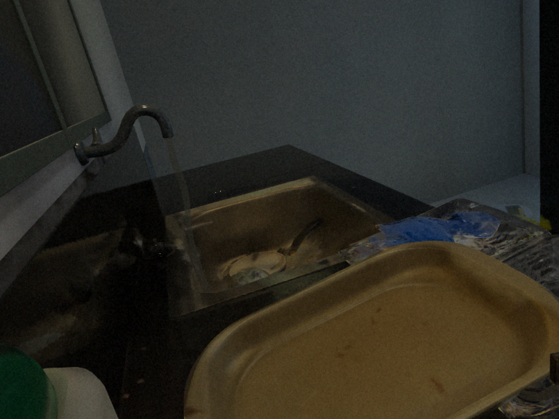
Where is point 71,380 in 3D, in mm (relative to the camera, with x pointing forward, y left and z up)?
(108, 53, -44)

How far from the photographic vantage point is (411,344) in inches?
15.23

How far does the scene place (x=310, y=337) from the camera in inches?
17.50

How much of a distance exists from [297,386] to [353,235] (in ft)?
1.656

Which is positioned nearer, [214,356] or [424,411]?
[424,411]

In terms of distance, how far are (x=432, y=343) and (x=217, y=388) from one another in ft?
0.682

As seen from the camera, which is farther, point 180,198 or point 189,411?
point 180,198

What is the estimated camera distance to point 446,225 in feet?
1.849

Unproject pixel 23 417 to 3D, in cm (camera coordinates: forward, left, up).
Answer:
(8.3, 4.9, -4.0)

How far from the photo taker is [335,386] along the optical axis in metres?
0.375

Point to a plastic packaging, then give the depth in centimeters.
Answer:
(489,227), 53.3 centimeters

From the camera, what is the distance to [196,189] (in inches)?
49.18

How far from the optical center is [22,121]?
0.494 m

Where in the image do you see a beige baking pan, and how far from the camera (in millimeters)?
(471,347), 359 millimeters

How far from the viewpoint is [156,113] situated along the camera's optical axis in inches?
28.72

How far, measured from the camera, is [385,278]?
47.5 centimetres

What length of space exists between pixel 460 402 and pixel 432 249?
17.4 centimetres

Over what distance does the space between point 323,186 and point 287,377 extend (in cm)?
65.0

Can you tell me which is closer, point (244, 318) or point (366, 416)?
point (366, 416)
